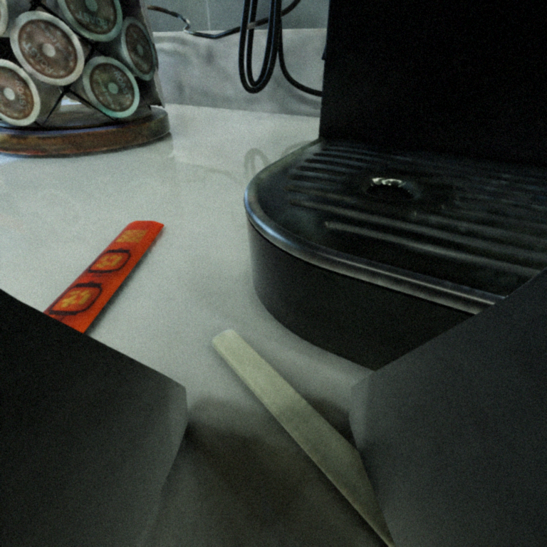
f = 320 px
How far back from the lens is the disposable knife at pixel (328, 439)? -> 8.3 cm
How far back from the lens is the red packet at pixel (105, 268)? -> 14.4 cm
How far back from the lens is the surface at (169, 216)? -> 20.1 cm
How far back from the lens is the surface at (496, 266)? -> 8.6 cm
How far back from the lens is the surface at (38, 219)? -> 19.8 cm
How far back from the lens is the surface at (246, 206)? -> 11.9 cm
